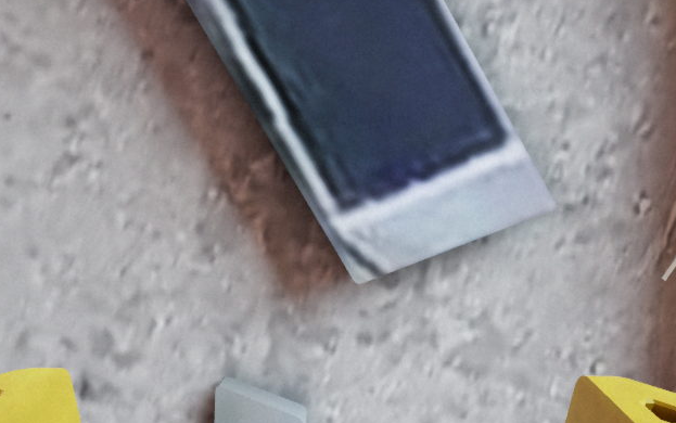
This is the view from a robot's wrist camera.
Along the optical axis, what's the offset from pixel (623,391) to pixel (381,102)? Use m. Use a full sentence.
Measured from the camera, pixel (381,102) sits behind pixel (623,391) by 0.055 meters.
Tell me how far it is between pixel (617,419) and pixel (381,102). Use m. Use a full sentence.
A straight line from pixel (617,419) to pixel (381,102) would be 0.079 meters long.
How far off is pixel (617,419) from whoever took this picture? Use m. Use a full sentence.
Pixel (617,419) lies at roughly 0.080 meters from the camera.
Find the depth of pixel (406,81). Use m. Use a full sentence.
The depth of pixel (406,81) is 0.139 meters.
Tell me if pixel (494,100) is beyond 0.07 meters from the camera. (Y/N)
Y
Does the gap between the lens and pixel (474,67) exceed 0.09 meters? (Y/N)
Y
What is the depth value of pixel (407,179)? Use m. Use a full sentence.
The distance between the lens and pixel (407,179) is 0.140 meters.
